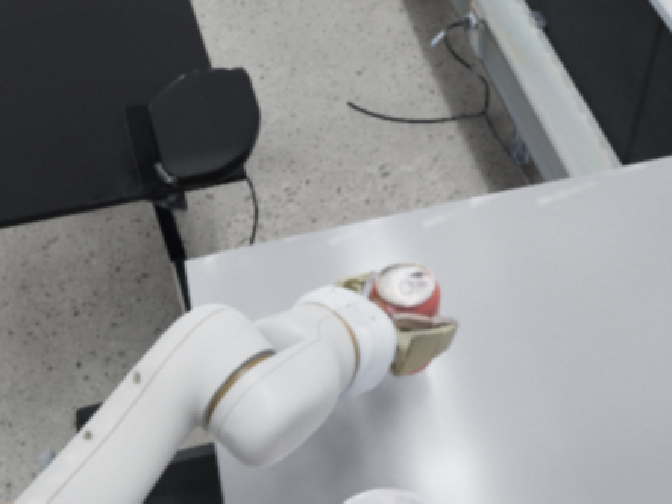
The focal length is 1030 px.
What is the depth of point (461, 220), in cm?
118.1
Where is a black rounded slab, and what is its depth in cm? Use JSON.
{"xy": [196, 143], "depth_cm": 156.7}
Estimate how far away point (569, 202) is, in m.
1.186
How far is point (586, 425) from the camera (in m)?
1.016
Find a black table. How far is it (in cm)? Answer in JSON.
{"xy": [56, 29], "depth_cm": 181.5}
